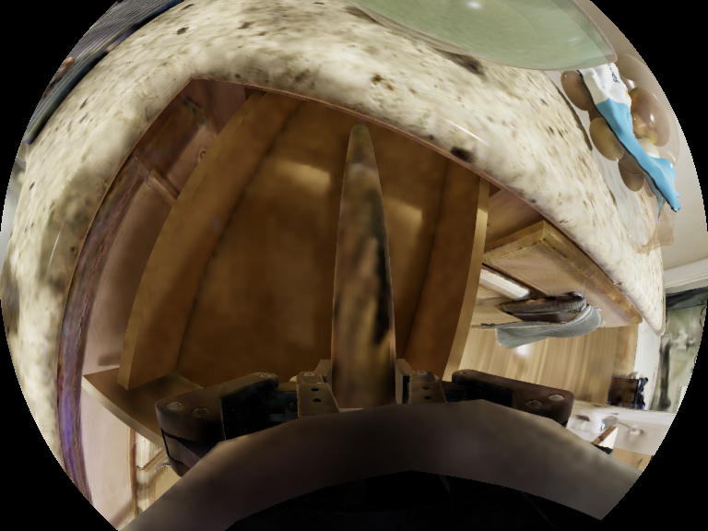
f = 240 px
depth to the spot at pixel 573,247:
0.216 meters.
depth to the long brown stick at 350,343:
0.133 meters.
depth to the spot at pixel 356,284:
0.151 meters.
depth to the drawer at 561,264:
0.235 meters.
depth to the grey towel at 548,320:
0.368 meters.
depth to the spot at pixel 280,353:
0.229 meters.
